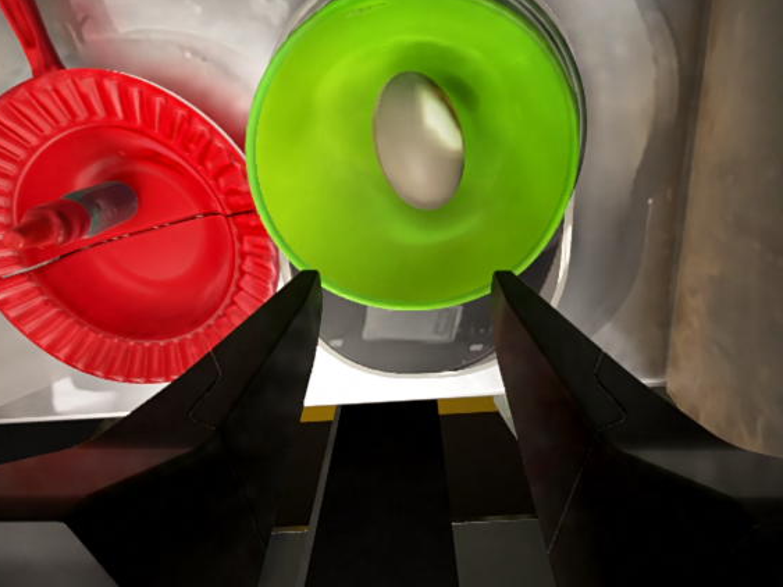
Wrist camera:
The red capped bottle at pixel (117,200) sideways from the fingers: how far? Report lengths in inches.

Left: 5.9 inches

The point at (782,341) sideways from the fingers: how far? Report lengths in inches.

Right: 6.0 inches

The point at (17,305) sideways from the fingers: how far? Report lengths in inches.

Left: 8.2 inches

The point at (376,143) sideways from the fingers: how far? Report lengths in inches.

Left: 0.5 inches

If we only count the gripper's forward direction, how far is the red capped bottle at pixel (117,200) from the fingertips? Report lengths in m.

0.121 metres

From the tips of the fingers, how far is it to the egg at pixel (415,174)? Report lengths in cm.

7.2 centimetres

